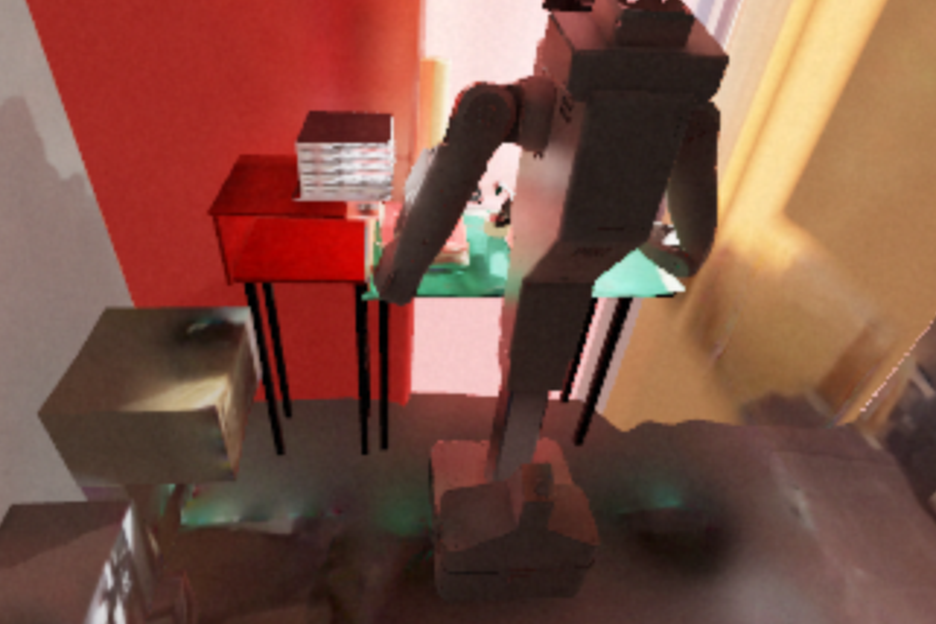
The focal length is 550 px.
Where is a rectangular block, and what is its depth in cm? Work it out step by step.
Pixel: (325, 129)
Endpoints: (300, 129), (390, 133)
Span in the image = sqrt((390 - 300)^2 + (133 - 129)^2) = 90 px
Physical span ≈ 23.9 cm
Depth = focal length * physical span / span in the image = 550 * 23.9 / 90 = 146.1 cm
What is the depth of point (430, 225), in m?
1.17
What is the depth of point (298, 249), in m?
1.74
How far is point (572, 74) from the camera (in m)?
0.87
